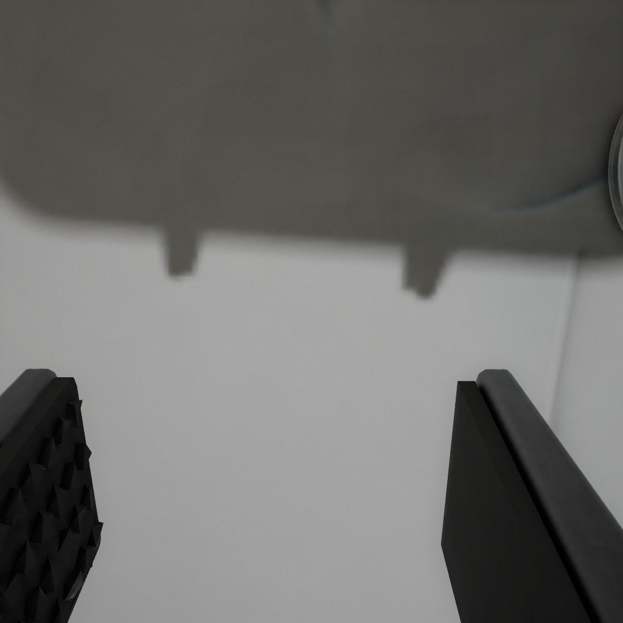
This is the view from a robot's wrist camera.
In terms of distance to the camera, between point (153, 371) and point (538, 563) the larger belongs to point (153, 371).
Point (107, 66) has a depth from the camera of 6 inches.
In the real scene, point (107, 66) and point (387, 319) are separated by 3 inches, point to point.
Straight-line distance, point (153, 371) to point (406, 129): 3 inches.
